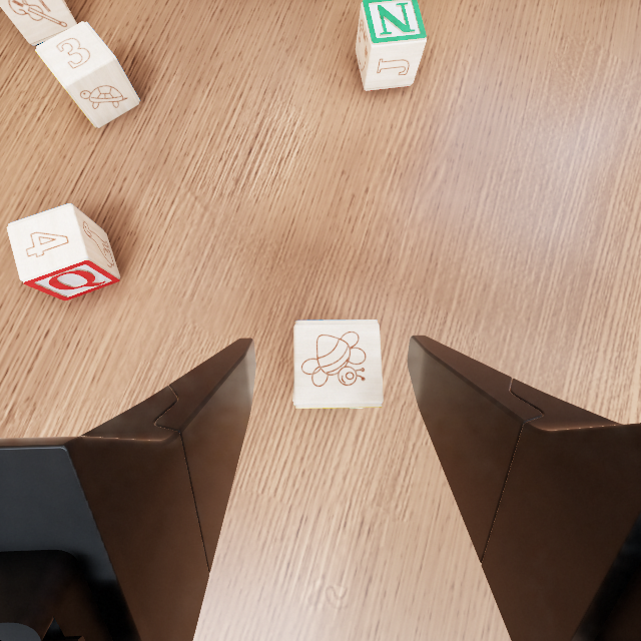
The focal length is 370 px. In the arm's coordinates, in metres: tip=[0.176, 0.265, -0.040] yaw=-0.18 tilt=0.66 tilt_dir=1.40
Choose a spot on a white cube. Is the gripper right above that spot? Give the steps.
White cube: at (381, 66)
Going straight down, the gripper lands at: (329, 357)
Error right in the image ≈ 0.035 m
Error up in the image ≈ 0.163 m
Image right, in the arm's axes = (cos(yaw), sin(yaw)) = (cos(-0.18), sin(-0.18)) = (0.984, -0.179)
Image up, in the arm's axes = (-sin(yaw), cos(yaw)) = (0.179, 0.984)
Move = error right × image right + error up × image up = 0.035 × (0.984, -0.179) + 0.163 × (0.179, 0.984) = (0.064, 0.154) m
Goal = tip + move = (0.176, 0.265) + (0.064, 0.154) = (0.240, 0.419) m
Distance to move = √(0.064² + 0.154²) = 0.167 m
Lined up (within 0.02 m)? 0.167 ≥ 0.02, so no
